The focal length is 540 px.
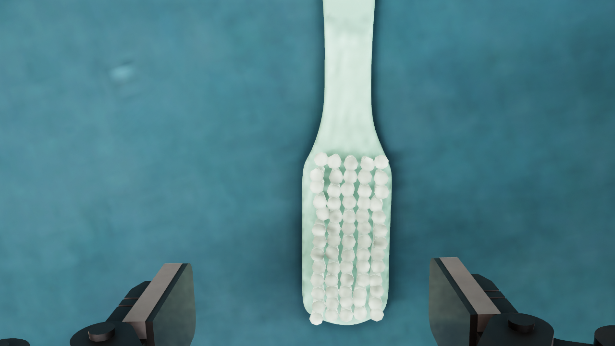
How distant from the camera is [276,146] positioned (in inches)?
8.40

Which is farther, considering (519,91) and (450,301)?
(519,91)

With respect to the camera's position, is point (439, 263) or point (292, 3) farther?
point (292, 3)

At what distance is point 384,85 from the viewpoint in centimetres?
20.6

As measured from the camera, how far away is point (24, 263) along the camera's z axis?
22.9 cm

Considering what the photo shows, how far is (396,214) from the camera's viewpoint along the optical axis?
0.215 metres

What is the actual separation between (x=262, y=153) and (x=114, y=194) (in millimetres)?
64

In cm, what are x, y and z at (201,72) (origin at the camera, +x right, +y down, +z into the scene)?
(-4.2, -3.9, 21.0)

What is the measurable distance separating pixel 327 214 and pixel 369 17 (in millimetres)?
74

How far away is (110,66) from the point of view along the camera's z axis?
212mm

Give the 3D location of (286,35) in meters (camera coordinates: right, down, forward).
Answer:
(-0.008, -0.053, 0.205)

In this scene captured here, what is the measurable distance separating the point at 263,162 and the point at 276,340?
7.7 cm

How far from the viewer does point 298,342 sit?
0.747 ft

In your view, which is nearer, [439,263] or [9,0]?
[439,263]

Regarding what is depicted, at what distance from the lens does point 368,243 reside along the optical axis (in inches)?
7.80

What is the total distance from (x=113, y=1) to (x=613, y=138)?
0.199 metres

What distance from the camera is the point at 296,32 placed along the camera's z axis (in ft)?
0.672

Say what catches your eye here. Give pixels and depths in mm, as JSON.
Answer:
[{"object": "light green brush", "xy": [360, 280], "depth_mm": 201}]
